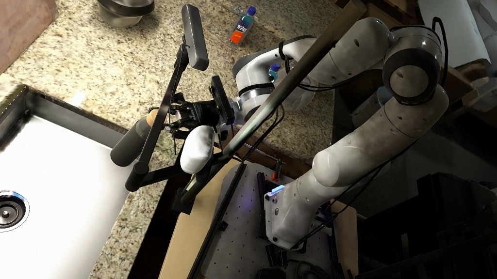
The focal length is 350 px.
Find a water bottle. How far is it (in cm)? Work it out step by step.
Location: (241, 30)
Opposite edges: (232, 44), (249, 14)
Size in pixels = √((249 − 232)² + (44 − 14)²) = 34 px
Real size ≈ 14.9 cm
Distance = focal length × real size / size in pixels = 350 × 14.9 / 34 = 153.4 cm
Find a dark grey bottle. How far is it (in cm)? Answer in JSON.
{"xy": [135, 139], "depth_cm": 90.8}
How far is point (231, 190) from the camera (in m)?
1.142
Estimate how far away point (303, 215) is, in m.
1.079
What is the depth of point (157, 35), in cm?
129.5
